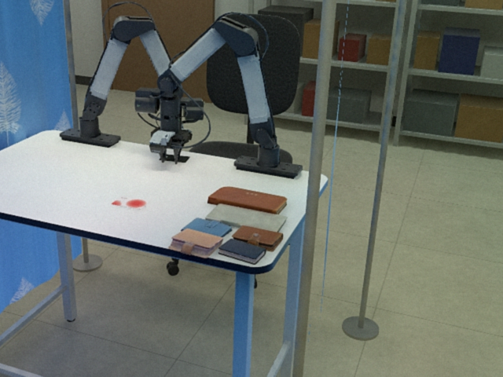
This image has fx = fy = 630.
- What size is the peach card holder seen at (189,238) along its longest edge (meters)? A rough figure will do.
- 0.1 meters
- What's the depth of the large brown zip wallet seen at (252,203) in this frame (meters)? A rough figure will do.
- 1.6 meters
